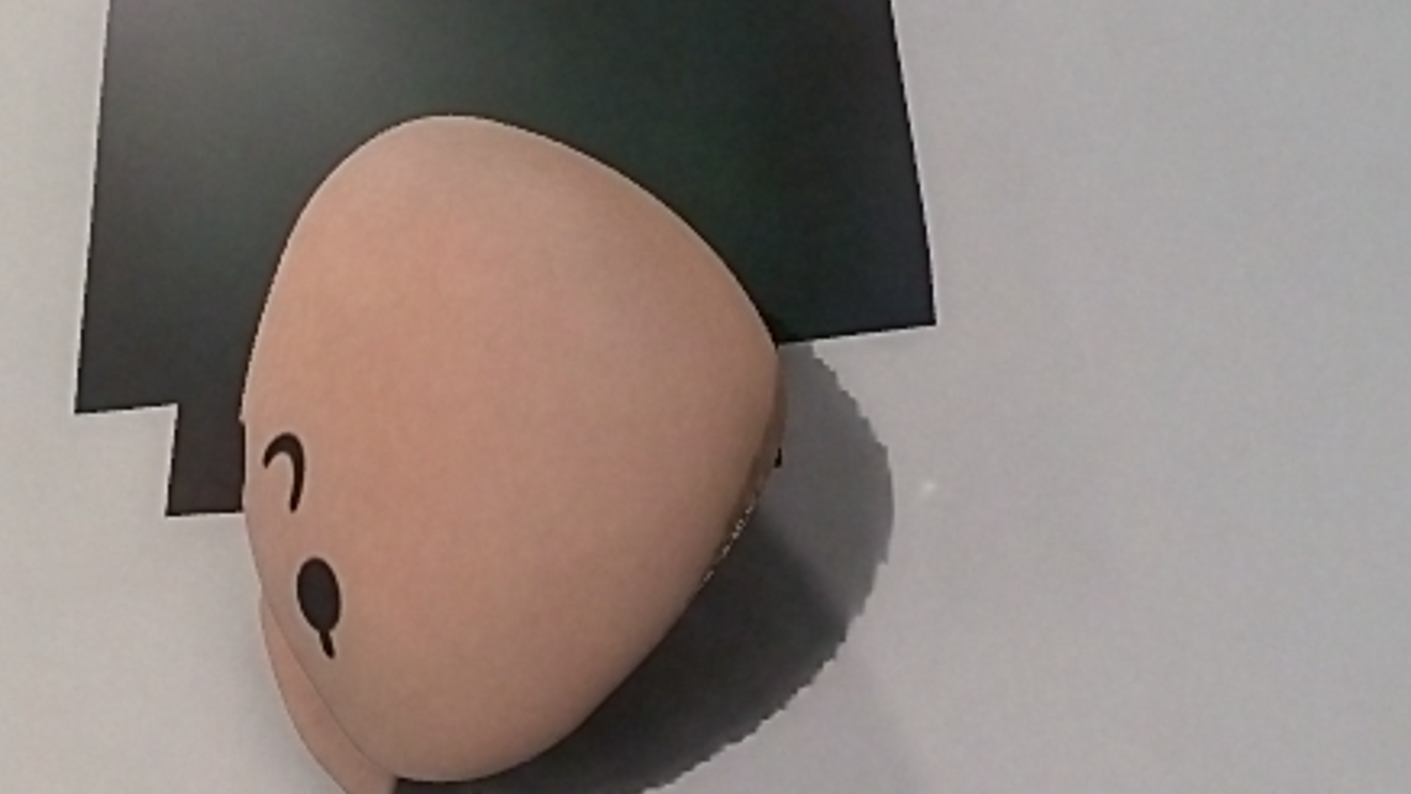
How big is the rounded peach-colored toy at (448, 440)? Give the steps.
Actual size: about 7.4 cm
Opposite edges: (278, 269), (655, 647)
Size in the image = sqrt((655 - 278)^2 + (647 - 269)^2) = 534 px
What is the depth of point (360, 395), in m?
0.263
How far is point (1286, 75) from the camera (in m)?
0.369
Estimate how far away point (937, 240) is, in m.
0.356
